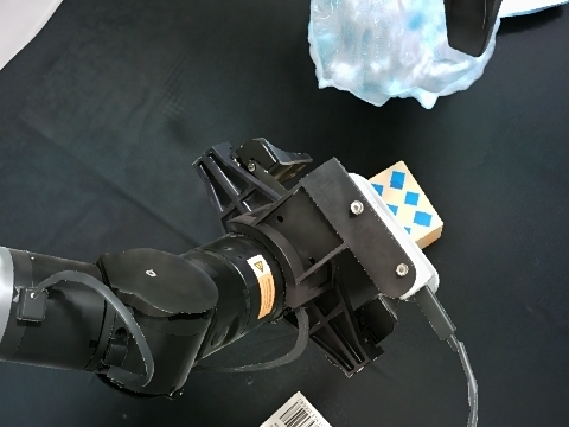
Prompt: Between the point at x=84, y=163 and the point at x=223, y=174, what's closest to the camera?
Response: The point at x=223, y=174

Prompt: Camera distance of the point at x=538, y=222 in centimetres?
Response: 108.0 cm

Prompt: In the actual world, the point at x=538, y=222 is how far from the point at x=424, y=170 in centimetres?
Response: 9.3 cm

